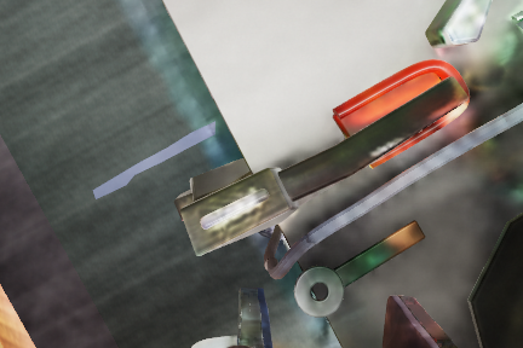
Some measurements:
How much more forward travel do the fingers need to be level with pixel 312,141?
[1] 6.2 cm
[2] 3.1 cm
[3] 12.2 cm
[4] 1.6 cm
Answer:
1
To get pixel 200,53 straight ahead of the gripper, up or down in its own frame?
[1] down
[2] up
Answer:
2
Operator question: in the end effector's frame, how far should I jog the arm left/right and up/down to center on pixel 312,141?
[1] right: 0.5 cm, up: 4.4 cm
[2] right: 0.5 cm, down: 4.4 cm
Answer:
1
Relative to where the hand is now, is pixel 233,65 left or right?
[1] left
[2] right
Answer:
1
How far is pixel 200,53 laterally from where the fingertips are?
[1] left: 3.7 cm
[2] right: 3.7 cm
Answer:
1
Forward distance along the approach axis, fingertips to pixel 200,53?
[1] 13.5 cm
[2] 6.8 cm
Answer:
2
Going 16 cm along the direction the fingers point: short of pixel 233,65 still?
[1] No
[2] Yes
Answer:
1
